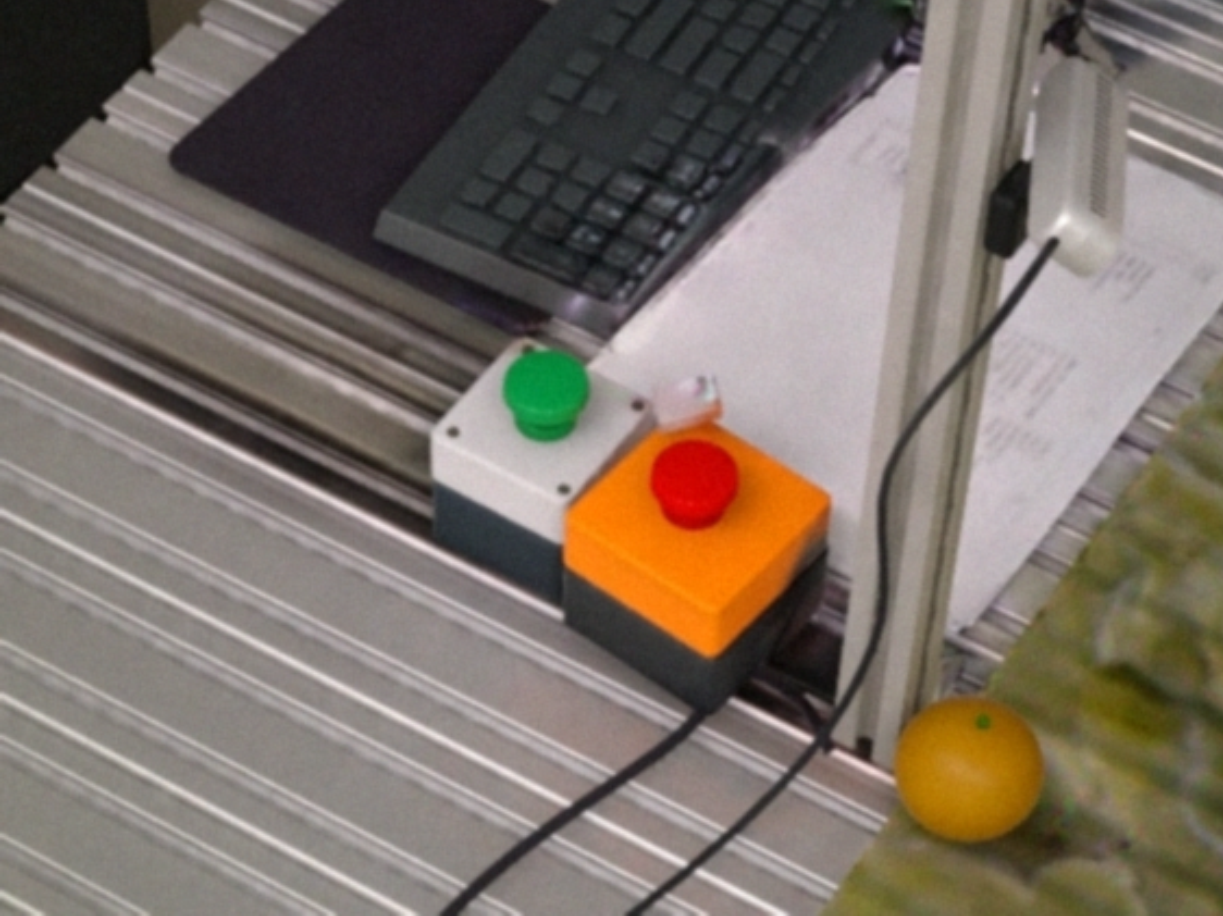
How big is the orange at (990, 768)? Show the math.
Physical span ≈ 6.1 cm
Endpoints: (894, 768), (1044, 768)
Span in the image = 1044 − 894 = 150 px
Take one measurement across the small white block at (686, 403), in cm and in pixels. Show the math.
Physical span ≈ 2.9 cm
Endpoints: (655, 411), (719, 395)
Span in the image = √((719 − 655)² + (411 − 395)²) = 66 px
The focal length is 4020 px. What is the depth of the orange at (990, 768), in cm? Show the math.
Depth = focal length × physical span ÷ span in the image = 4020 × 6.1 ÷ 150 = 163.5 cm
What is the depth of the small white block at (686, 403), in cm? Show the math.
Depth = focal length × physical span ÷ span in the image = 4020 × 2.9 ÷ 66 = 176.6 cm
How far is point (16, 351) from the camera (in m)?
1.825
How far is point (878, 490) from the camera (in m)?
1.567
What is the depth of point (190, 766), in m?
1.674
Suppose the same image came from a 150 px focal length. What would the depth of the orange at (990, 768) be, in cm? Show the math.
Depth = focal length × physical span ÷ span in the image = 150 × 6.1 ÷ 150 = 6.1 cm
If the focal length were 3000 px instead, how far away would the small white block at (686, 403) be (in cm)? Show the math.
Depth = focal length × physical span ÷ span in the image = 3000 × 2.9 ÷ 66 = 131.8 cm
